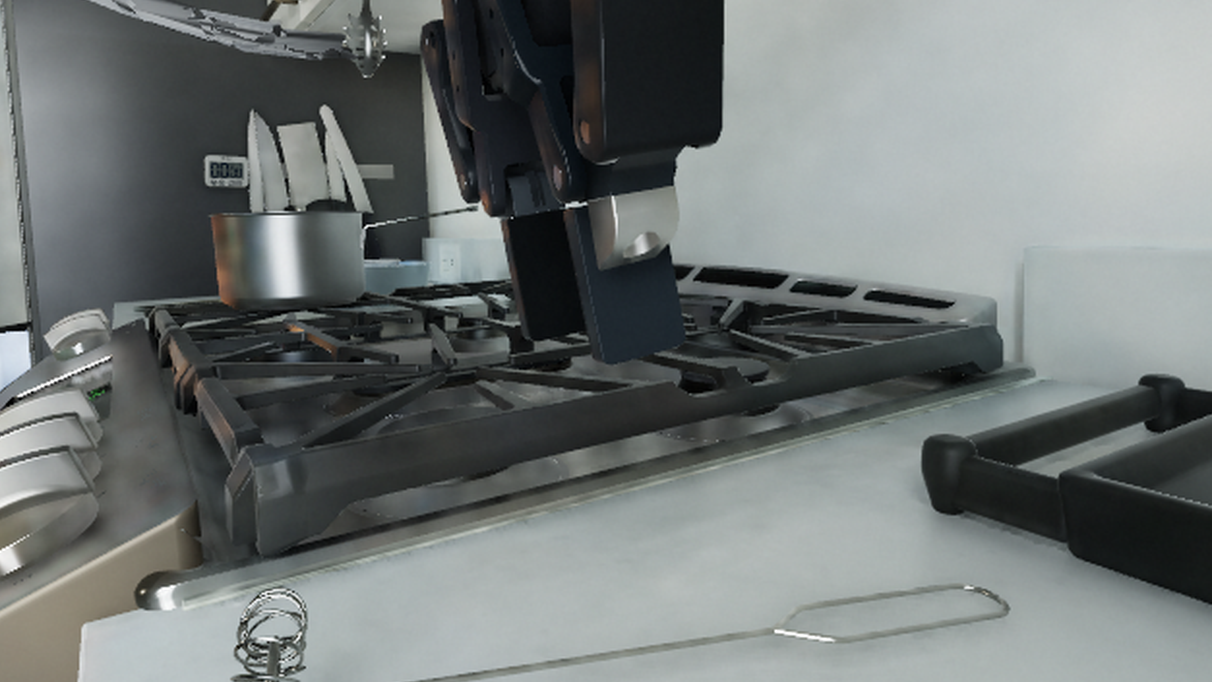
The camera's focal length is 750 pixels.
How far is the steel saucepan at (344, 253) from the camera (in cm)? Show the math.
Actual span ≈ 10.5 cm
Edges: (343, 211), (346, 303)
Apparent span = √((346 - 343)² + (303 - 211)²) = 92 px
Depth = focal length × actual span / apparent span = 750 × 10.5 / 92 = 85.6 cm
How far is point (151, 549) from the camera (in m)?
0.27
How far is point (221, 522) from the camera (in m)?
0.42
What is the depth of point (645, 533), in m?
0.32
